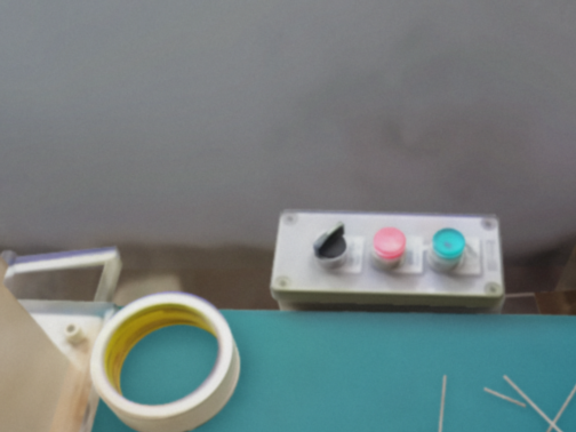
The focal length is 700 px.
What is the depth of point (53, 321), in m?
0.516
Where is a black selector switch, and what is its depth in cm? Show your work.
Position in the image: (329, 241)
Edges: (324, 233), (342, 254)
Apparent size = √((342 - 324)² + (254 - 233)²) = 28 px
Physical size ≈ 2.2 cm
Distance = focal length × physical size / apparent size = 700 × 2.2 / 28 = 55.0 cm
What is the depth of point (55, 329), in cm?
51.2
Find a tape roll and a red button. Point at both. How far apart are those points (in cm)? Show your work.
Tape roll: pixel (209, 397), depth ≈ 46.8 cm
Red button: pixel (389, 244), depth ≈ 51.9 cm
Gap across the image ≈ 16.0 cm
Depth gap = 51.9 - 46.8 = 5.1 cm
Total distance = √(gap across the image² + depth gap²) = √(16.0² + 5.1²) = 16.8 cm
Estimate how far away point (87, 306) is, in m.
0.522
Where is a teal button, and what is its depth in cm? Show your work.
Position in the image: (455, 246)
Edges: (432, 243), (465, 243)
Apparent size = 465 - 432 = 33 px
Physical size ≈ 2.4 cm
Distance = focal length × physical size / apparent size = 700 × 2.4 / 33 = 50.9 cm
